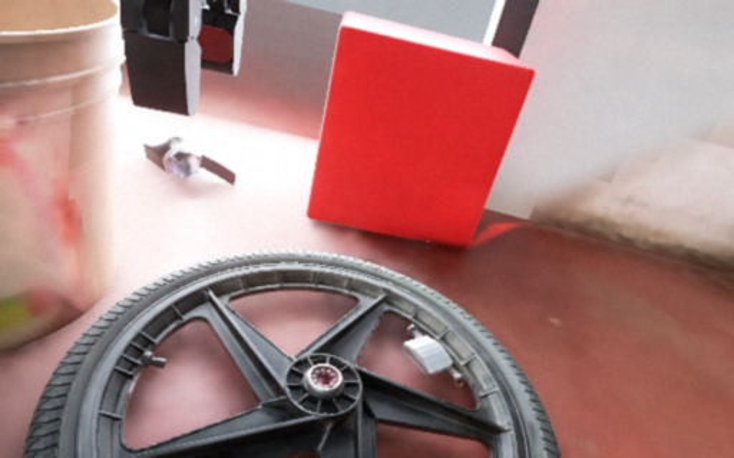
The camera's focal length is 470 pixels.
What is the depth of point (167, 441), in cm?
40.5
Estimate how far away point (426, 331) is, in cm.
60.2
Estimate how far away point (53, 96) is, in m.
0.406
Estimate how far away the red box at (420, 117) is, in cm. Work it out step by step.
Real span: about 34.8 cm
Edges: (391, 234), (441, 34)
Span in pixels = sqrt((441 - 391)^2 + (234 - 34)^2) = 206 px
Distance = focal length * real span / span in pixels = 470 * 34.8 / 206 = 79.4 cm
